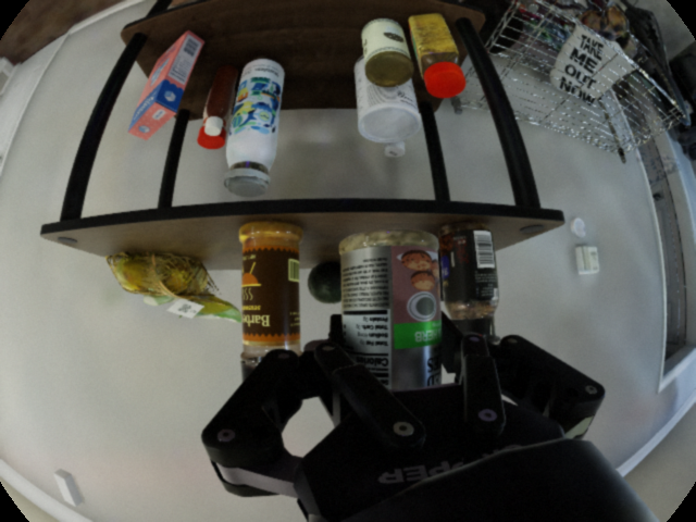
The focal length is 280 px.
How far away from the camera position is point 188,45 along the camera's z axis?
0.987 ft

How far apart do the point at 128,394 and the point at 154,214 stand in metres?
0.642

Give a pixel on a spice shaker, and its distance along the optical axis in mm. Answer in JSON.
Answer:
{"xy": [269, 332], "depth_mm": 206}

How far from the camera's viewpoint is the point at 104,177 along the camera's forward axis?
59.1 centimetres

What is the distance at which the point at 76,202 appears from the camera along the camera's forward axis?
22.1 centimetres

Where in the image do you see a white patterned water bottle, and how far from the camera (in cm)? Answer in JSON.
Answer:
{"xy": [262, 78], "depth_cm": 37.5}

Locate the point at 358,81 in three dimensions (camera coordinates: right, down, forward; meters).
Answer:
(0.017, -0.303, 0.413)

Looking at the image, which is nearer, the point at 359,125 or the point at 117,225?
the point at 117,225

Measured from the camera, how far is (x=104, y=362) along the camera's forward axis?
1.722 ft

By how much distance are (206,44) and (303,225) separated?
1.307 ft

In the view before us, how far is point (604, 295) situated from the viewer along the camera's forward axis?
67.7cm

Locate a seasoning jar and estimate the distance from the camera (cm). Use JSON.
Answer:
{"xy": [470, 240], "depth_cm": 22.6}

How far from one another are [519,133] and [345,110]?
20.53 inches

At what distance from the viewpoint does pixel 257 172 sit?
353 mm

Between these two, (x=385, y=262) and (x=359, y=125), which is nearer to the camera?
(x=385, y=262)

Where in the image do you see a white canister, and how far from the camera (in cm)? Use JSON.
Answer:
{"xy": [364, 87], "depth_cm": 39.4}

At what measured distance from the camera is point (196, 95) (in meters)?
0.455

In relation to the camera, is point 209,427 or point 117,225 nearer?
point 209,427

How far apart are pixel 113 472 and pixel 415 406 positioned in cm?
100.9

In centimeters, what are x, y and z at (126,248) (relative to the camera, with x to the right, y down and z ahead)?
(-27.9, -1.6, 28.2)

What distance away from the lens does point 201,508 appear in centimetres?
49.0
